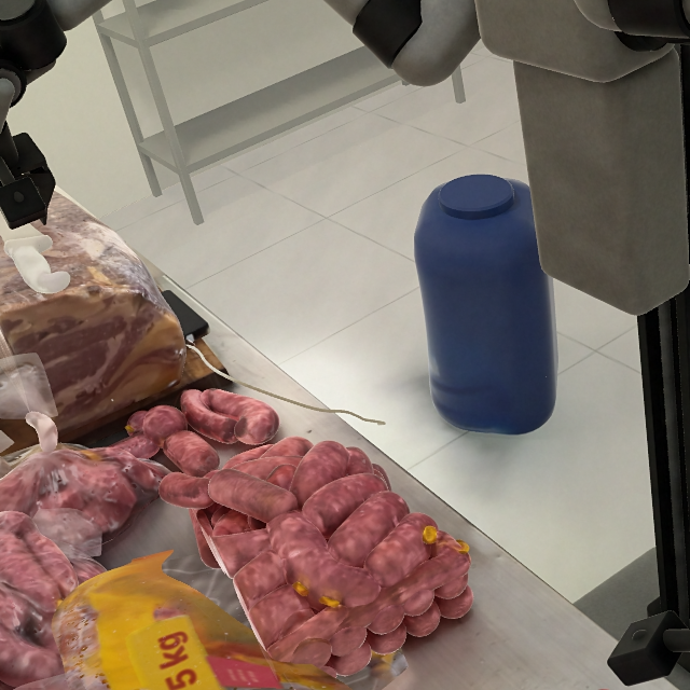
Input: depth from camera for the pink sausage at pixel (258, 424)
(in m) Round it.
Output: 1.3 m
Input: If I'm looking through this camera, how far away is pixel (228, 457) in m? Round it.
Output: 1.3 m
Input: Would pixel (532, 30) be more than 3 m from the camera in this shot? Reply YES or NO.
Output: NO
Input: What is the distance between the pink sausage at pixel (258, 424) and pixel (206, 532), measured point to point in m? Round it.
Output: 0.2 m
